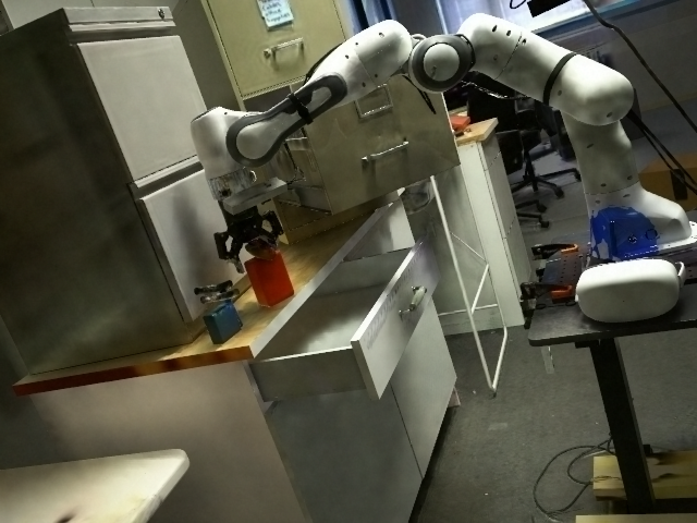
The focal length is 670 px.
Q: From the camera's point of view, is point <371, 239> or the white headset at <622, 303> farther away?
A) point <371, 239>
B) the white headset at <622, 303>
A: A)
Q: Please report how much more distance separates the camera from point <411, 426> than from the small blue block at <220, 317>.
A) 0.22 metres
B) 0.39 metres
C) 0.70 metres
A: C)
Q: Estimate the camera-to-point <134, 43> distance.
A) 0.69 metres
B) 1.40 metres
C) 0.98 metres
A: B)
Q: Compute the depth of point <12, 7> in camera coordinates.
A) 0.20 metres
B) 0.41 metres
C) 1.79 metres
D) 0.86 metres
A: C)
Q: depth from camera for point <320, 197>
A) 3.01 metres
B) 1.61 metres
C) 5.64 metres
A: B)
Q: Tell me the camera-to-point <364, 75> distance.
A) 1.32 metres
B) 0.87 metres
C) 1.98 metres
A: A)
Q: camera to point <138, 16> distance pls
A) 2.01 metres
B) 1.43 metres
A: B)
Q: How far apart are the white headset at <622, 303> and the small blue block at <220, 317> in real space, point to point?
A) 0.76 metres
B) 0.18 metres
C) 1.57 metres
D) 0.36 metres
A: A)
